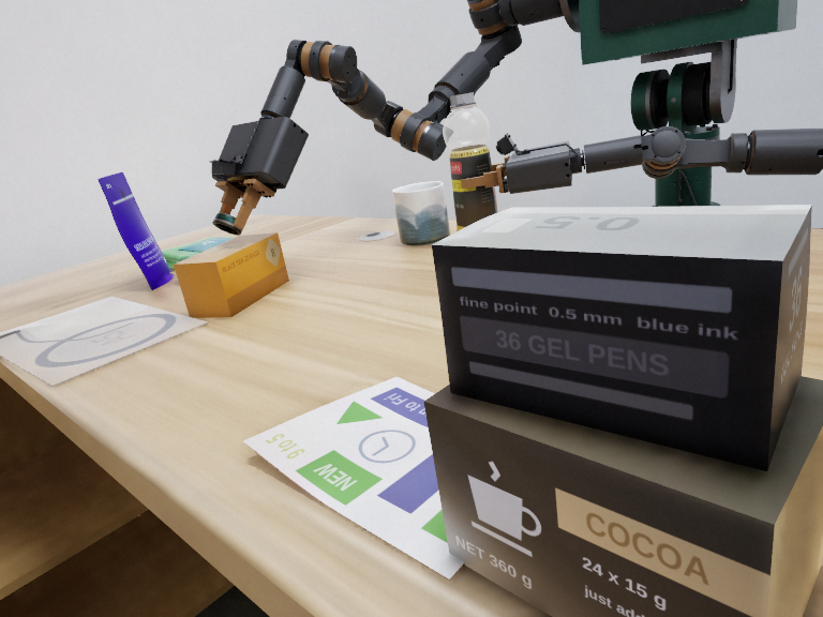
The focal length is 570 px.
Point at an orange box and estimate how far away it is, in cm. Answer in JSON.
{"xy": [232, 272], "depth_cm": 76.5}
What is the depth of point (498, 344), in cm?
24.8
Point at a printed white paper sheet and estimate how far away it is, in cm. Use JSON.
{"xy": [377, 488], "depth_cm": 36.9}
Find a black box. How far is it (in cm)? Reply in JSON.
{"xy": [697, 319], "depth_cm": 19.0}
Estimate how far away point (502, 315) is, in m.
0.241
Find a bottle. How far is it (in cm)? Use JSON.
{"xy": [470, 140], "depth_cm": 83.9}
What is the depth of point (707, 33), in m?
0.930
